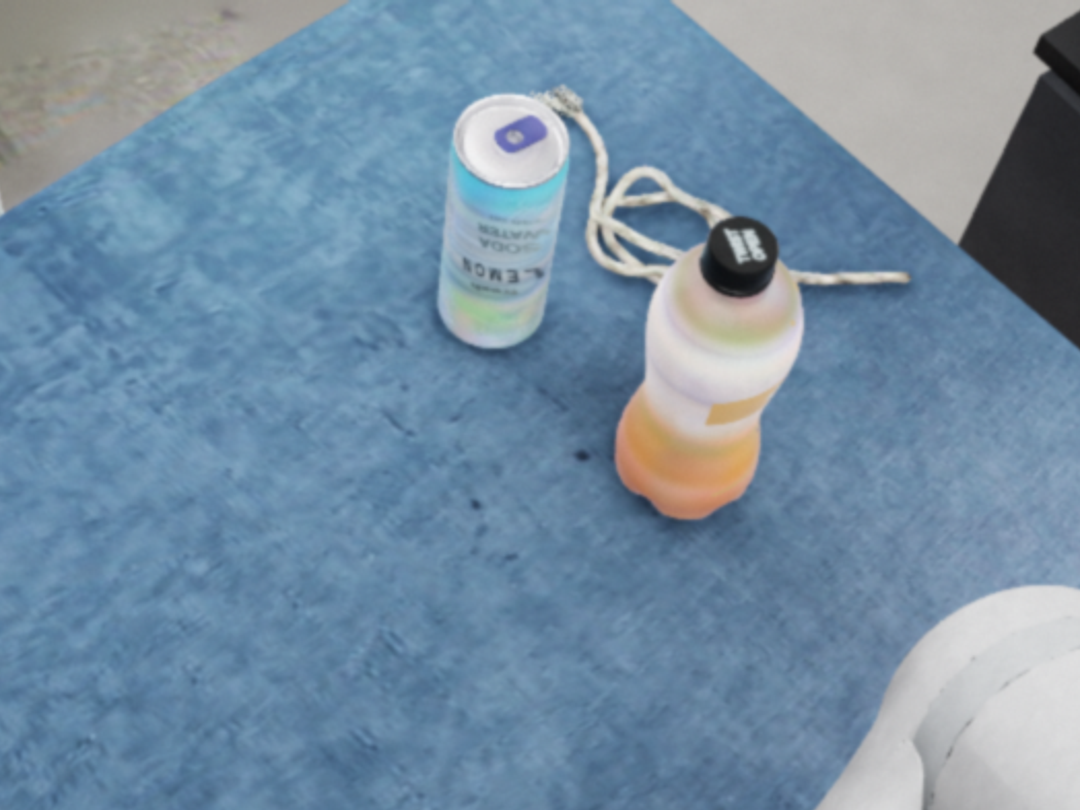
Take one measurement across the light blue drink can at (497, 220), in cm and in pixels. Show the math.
Physical size: about 5.5 cm
Edge pixels: (445, 216), (558, 226)
Size in pixels = sqrt((558 - 445)^2 + (226 - 216)^2) = 113 px
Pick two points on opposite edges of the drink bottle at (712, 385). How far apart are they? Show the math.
Physical size: about 5.8 cm
Edge pixels: (647, 368), (768, 400)
Size in pixels = sqrt((768 - 647)^2 + (400 - 368)^2) = 125 px
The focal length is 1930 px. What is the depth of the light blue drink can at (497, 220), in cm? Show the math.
Distance from the camera = focal length * physical size / size in pixels = 1930 * 5.5 / 113 = 93.9 cm
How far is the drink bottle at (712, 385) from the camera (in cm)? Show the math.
Distance from the camera = focal length * physical size / size in pixels = 1930 * 5.8 / 125 = 89.6 cm
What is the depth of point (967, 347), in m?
1.055
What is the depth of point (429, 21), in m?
1.119
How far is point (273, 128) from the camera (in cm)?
106.9
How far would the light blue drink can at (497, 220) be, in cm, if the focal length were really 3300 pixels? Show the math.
Distance from the camera = focal length * physical size / size in pixels = 3300 * 5.5 / 113 = 160.6 cm
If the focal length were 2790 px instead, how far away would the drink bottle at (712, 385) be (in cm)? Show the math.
Distance from the camera = focal length * physical size / size in pixels = 2790 * 5.8 / 125 = 129.5 cm
